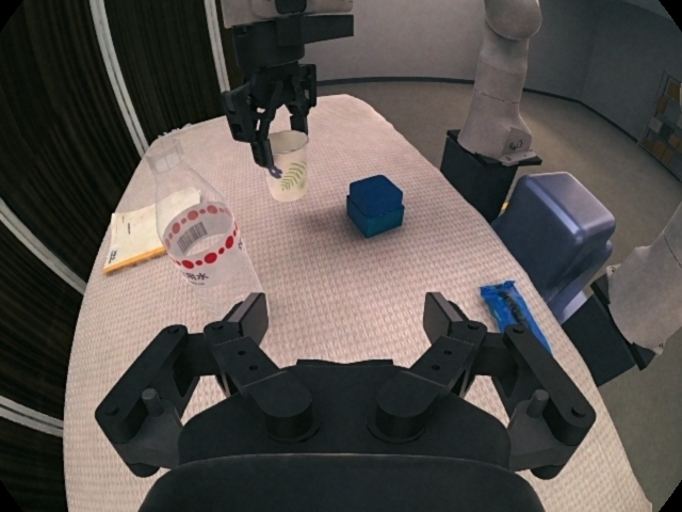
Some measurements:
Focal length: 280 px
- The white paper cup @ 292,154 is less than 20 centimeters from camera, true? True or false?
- False.
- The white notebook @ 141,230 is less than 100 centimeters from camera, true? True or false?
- True.
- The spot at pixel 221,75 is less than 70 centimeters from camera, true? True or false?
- False.
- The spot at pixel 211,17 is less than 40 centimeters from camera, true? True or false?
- False.
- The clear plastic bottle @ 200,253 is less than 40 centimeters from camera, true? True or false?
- True.
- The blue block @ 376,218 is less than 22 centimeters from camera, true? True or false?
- False.
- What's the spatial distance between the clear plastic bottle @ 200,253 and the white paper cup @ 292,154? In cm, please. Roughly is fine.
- 18 centimeters.
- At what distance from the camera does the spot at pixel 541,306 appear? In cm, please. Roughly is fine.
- 31 centimeters.
